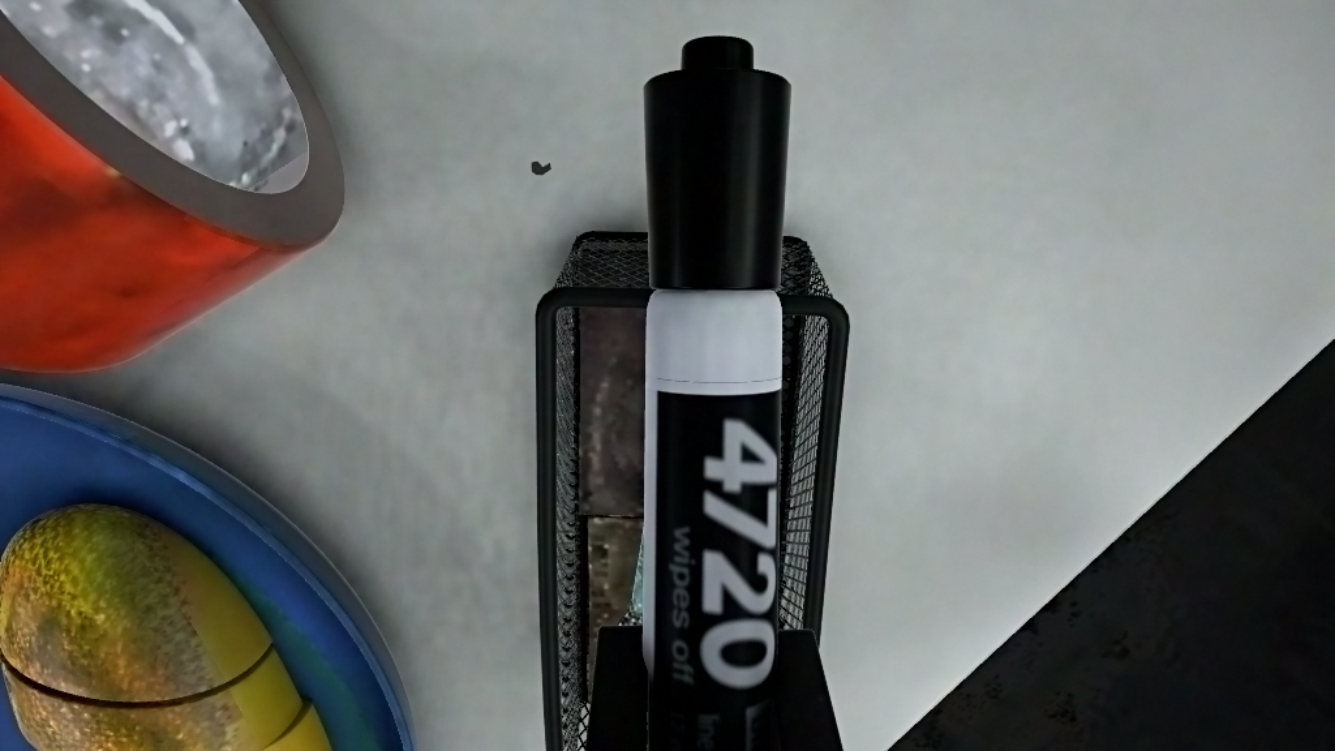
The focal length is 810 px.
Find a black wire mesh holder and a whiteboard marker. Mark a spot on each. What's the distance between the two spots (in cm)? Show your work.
Black wire mesh holder: pixel (546, 433), depth ≈ 16.1 cm
Whiteboard marker: pixel (732, 473), depth ≈ 9.6 cm
Gap across the image ≈ 3.2 cm
Depth gap = 16.1 − 9.6 = 6.5 cm
Total distance = √(gap across the image² + depth gap²) = √(3.2² + 6.5²) = 7.2 cm
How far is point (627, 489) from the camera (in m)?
0.219
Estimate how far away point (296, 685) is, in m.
0.255
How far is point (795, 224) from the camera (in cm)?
20.7
